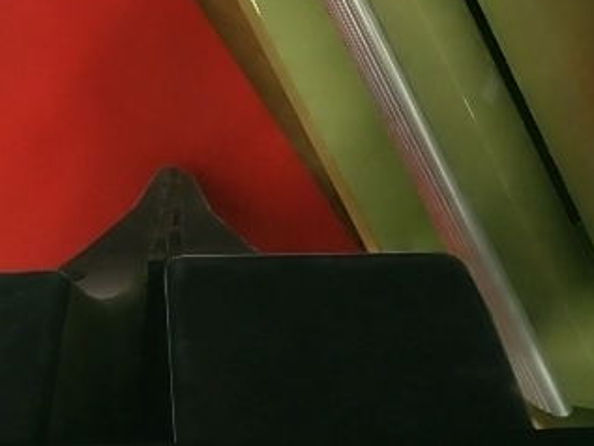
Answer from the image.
[request] Point (283, 147) closer than 75 mm to the lens? Answer in JSON.
[reply] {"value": false}
[request] what is distance of point (62, 237) to the camera
In millimetres, please. Answer in JSON.
[reply] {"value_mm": 147}
[request] What's the range from the camera to point (334, 137) (millimetres)? Answer in JSON.
[reply] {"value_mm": 162}
[request] Which one is closer up, point (568, 295) or point (478, 379)? Answer in JSON.
[reply] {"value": "point (478, 379)"}
[request] In this picture, how far from the camera is point (96, 145) (millimetres)? Answer in JSON.
[reply] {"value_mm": 143}
